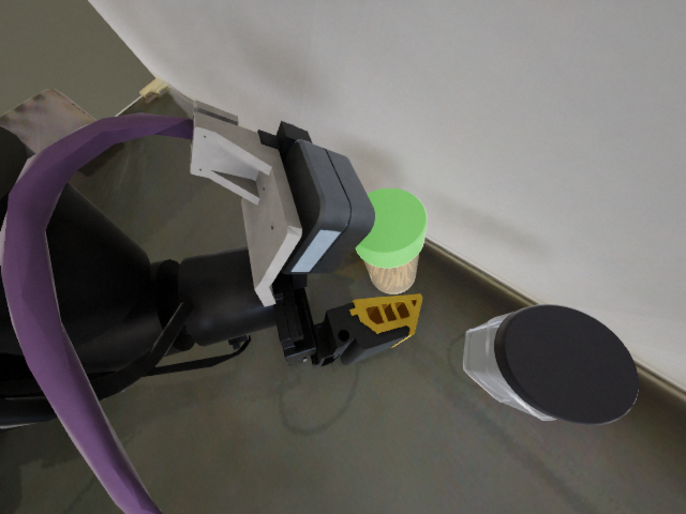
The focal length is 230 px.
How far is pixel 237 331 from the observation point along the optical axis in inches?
5.28

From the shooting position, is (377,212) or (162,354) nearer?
(162,354)

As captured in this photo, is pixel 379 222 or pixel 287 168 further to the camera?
pixel 379 222

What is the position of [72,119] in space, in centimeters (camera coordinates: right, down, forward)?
(-58.3, -29.7, 49.5)

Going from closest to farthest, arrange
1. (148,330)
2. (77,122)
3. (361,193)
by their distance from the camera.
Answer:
(361,193)
(148,330)
(77,122)

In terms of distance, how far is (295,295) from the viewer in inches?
5.85

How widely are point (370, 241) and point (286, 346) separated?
74 mm

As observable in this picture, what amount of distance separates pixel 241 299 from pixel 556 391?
6.03 inches

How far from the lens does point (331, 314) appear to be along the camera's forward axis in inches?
4.82

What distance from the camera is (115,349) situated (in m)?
0.113

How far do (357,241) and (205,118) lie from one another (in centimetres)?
6.9

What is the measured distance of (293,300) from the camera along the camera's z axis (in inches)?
4.94

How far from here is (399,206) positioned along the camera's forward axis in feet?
0.439

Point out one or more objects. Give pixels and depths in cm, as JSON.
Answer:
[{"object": "jar lid", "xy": [600, 375], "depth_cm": 9.6}, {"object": "small cream block", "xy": [153, 90], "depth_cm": 49.6}]

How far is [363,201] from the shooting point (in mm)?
82

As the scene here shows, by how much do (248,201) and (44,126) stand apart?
0.725 m

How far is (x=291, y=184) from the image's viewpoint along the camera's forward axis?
0.291 feet

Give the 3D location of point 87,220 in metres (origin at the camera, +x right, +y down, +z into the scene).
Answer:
(-0.087, -0.013, 0.078)
